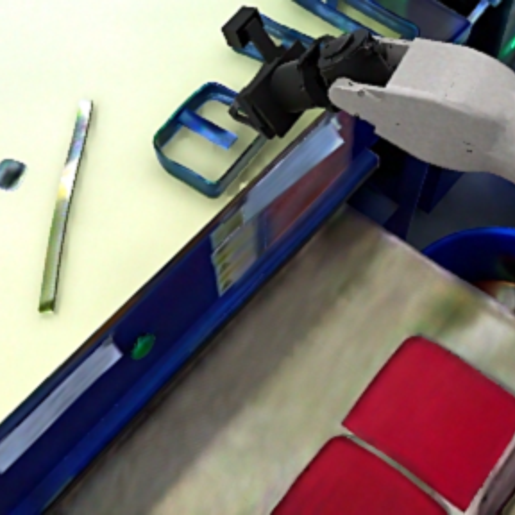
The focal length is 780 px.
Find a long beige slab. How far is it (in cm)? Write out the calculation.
Location: (422, 431)
Opposite edges: (377, 375), (498, 461)
Size in the image = √((498 - 377)² + (461 - 375)²) = 148 px
Real size ≈ 22.1 cm
Distance = focal length × real size / size in the image = 780 × 22.1 / 148 = 116.5 cm
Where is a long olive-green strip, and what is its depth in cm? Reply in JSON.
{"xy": [68, 179], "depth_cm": 94.3}
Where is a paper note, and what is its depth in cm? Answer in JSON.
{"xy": [261, 195], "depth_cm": 101.4}
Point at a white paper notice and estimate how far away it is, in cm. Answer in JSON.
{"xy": [99, 367], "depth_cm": 93.4}
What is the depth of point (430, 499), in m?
1.147
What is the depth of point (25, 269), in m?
0.897
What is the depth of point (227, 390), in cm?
120.5
